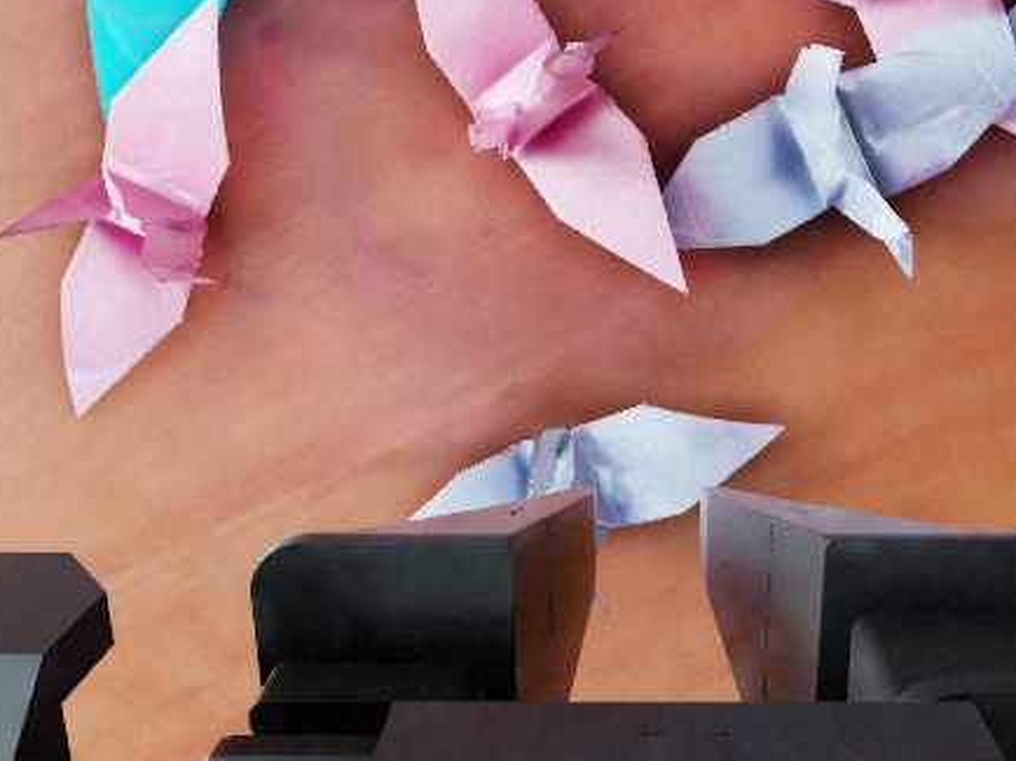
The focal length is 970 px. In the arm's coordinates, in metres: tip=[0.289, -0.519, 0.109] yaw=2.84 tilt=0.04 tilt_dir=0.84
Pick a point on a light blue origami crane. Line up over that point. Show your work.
Light blue origami crane: pixel (731, 188)
Spot straight below the gripper: (643, 323)
Error right in the image ≈ 0.024 m
Error up in the image ≈ 0.043 m
Image right, in the arm's axes = (cos(yaw), sin(yaw)) = (cos(2.84), sin(2.84)) = (-0.955, 0.297)
Image up, in the arm's axes = (-sin(yaw), cos(yaw)) = (-0.297, -0.955)
Move = error right * image right + error up * image up = 0.024 * (-0.955, 0.297) + 0.043 * (-0.297, -0.955) = (-0.036, -0.034) m
Target = tip + move = (0.289, -0.519) + (-0.036, -0.034) = (0.253, -0.553) m
Length of the move = sqrt((-0.036)^2 + (-0.034)^2) = 0.050 m
Lined up to begin with (within 0.02 m)? 0.050 >= 0.02, so no
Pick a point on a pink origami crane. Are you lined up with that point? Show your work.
Pink origami crane: pixel (122, 261)
Spot straight below the gripper: (643, 323)
Error right in the image ≈ -0.149 m
Error up in the image ≈ 0.023 m
Image right, in the arm's axes = (cos(yaw), sin(yaw)) = (cos(2.84), sin(2.84)) = (-0.955, 0.297)
Image up, in the arm's axes = (-sin(yaw), cos(yaw)) = (-0.297, -0.955)
Move = error right * image right + error up * image up = -0.149 * (-0.955, 0.297) + 0.023 * (-0.297, -0.955) = (0.135, -0.066) m
Target = tip + move = (0.289, -0.519) + (0.135, -0.066) = (0.424, -0.585) m
Length of the move = sqrt(0.135^2 + (-0.066)^2) = 0.150 m
Lined up (within 0.02 m)? 0.150 >= 0.02, so no
